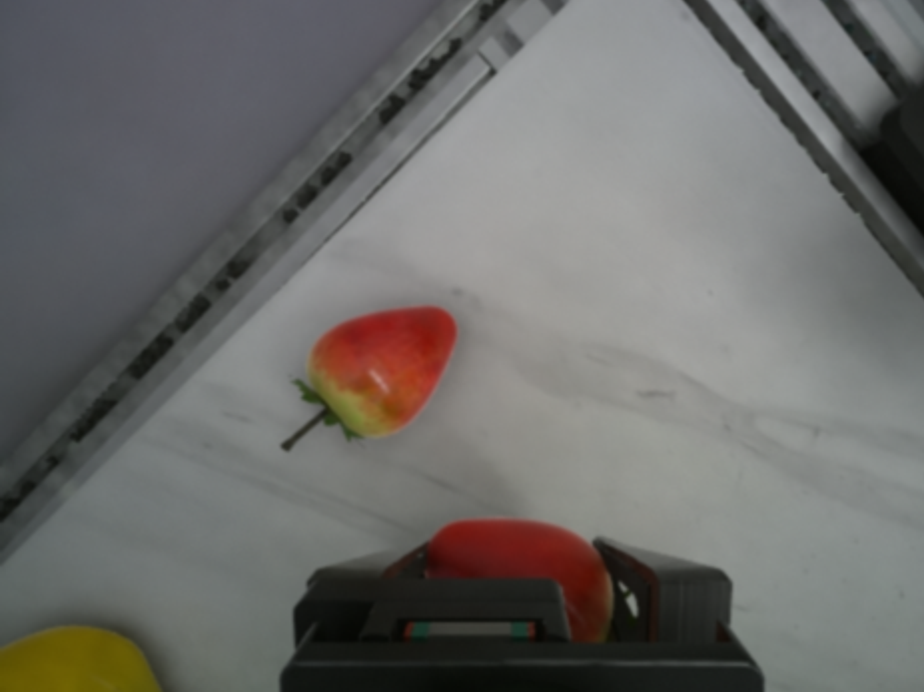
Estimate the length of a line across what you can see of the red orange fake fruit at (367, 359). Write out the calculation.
Actual size ≈ 5.2 cm
Edges: (365, 313), (371, 436)
Size in pixels = sqrt((371 - 365)^2 + (436 - 313)^2) = 123 px
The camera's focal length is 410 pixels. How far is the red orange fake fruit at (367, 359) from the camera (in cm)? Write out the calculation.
Depth = focal length * actual size / size in pixels = 410 * 5.2 / 123 = 17.3 cm
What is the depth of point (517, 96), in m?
0.205
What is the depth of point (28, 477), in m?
0.280
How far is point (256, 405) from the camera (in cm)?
22.5
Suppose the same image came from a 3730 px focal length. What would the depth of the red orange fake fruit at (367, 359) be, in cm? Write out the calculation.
Depth = focal length * actual size / size in pixels = 3730 * 5.2 / 123 = 157.7 cm
